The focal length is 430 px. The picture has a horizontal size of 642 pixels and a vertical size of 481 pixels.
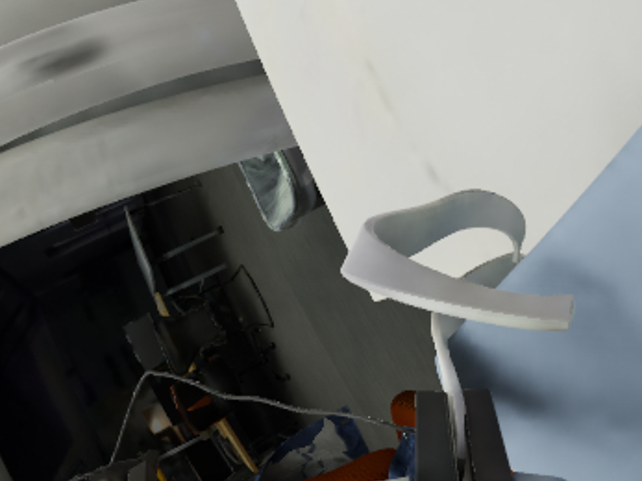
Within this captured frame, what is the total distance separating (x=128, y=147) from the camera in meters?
0.712

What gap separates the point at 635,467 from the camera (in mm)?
67

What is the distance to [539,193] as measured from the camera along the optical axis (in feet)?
0.803

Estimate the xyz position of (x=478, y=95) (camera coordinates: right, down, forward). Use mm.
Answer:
(100, -98, 259)

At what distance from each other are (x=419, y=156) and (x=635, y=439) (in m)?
0.286

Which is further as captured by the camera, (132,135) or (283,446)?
(283,446)

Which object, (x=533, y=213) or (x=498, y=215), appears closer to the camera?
(x=498, y=215)

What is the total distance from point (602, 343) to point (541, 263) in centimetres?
1.9

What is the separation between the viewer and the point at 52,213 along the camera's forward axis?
661mm

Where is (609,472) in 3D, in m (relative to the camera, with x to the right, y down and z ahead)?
(0.067, 0.057, 0.076)

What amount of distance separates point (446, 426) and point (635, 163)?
0.191ft

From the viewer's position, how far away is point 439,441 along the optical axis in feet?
0.231

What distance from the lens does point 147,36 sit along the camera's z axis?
63.2 centimetres

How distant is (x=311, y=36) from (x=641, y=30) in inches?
12.06

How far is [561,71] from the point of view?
0.201m

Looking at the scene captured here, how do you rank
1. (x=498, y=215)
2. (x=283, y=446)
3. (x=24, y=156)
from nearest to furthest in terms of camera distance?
1. (x=498, y=215)
2. (x=24, y=156)
3. (x=283, y=446)

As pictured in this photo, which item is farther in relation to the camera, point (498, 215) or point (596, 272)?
point (498, 215)

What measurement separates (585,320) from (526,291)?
13mm

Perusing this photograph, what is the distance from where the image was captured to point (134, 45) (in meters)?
0.625

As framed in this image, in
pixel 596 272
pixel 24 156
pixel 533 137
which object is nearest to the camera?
pixel 596 272

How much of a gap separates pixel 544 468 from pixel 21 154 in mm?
830

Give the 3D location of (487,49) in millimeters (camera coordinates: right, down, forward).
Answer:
(99, -123, 238)

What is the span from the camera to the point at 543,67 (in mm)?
211
